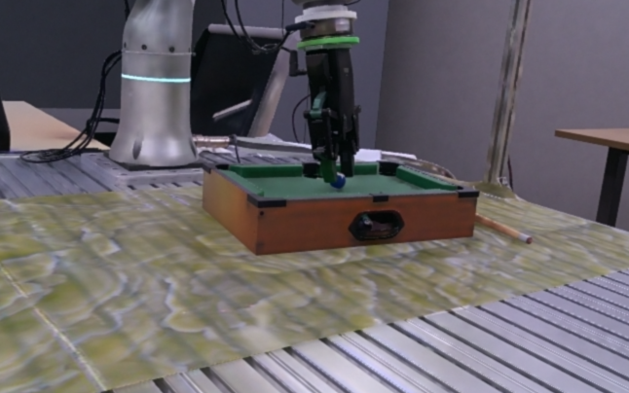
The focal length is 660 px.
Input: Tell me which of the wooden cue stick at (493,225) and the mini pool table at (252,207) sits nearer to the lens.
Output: mini pool table
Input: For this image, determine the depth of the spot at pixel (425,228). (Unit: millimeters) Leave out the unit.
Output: 939
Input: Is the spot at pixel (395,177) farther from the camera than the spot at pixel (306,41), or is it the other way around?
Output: spot at pixel (395,177)
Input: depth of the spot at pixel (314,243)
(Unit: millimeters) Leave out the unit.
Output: 861
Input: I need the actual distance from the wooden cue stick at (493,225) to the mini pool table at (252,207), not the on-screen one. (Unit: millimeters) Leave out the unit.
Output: 408
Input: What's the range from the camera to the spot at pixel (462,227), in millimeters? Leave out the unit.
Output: 969
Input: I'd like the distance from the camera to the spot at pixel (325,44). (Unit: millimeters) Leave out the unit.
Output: 924
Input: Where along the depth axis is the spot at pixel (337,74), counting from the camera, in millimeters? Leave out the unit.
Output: 934
